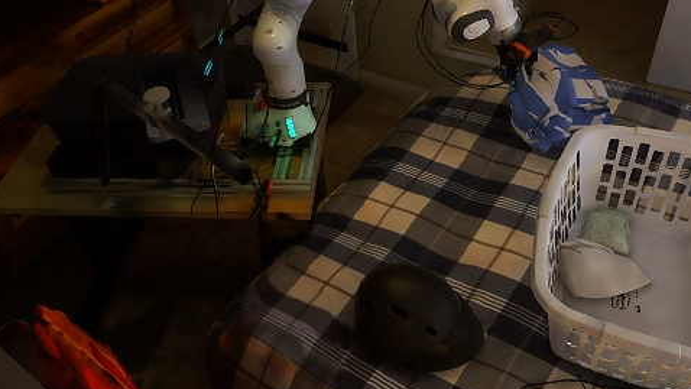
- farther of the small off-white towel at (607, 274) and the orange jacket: The small off-white towel.
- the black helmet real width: 1 ft.
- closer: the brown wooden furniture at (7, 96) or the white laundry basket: The white laundry basket.
